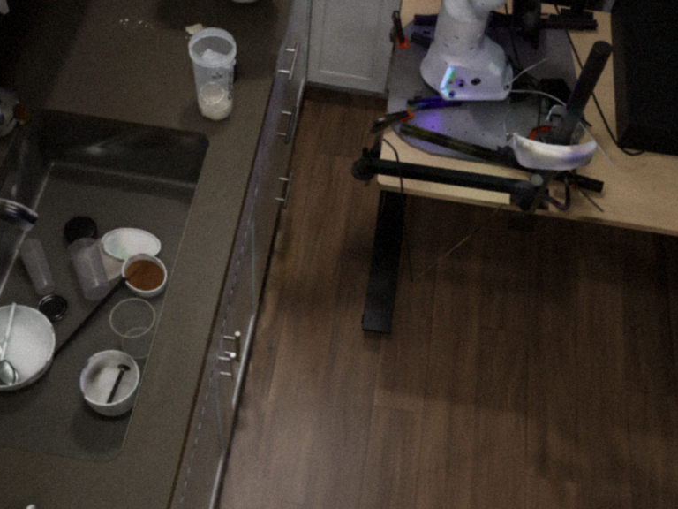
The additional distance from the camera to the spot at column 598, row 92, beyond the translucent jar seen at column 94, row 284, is 0.4 metres.
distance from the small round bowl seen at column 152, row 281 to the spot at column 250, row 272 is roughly 0.4 metres
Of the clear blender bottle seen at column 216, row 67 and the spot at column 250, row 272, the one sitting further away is the spot at column 250, row 272.
